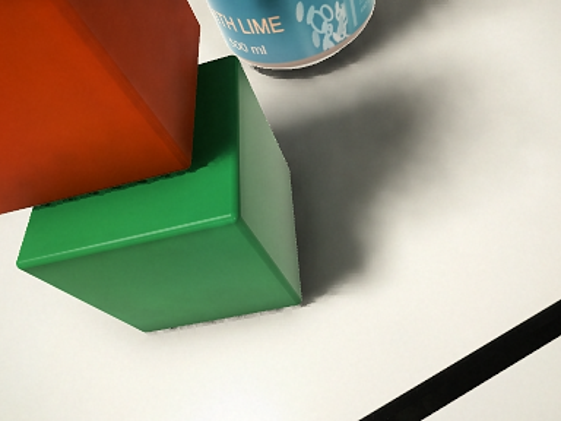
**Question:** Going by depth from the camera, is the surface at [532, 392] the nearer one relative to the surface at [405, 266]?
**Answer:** Yes.

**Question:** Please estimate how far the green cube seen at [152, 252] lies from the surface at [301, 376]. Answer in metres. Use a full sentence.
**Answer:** Measured in 3D, the distance from the green cube seen at [152, 252] to the surface at [301, 376] is 0.052 m.

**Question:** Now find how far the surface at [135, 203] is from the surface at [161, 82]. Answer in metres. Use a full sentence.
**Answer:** The straight-line distance between the surface at [161, 82] and the surface at [135, 203] is 0.025 m.

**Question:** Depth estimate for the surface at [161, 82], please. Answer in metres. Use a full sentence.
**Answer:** The range from the camera to the surface at [161, 82] is 0.084 m.

